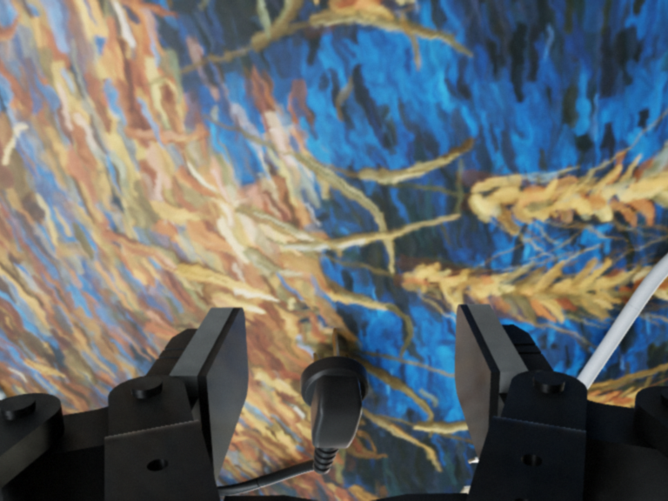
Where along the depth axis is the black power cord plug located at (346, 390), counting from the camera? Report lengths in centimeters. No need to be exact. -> About 30 cm.
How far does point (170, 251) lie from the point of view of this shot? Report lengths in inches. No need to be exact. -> About 12 in.
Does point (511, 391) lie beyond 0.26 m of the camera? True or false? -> False.
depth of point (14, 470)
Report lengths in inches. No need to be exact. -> About 4 in.
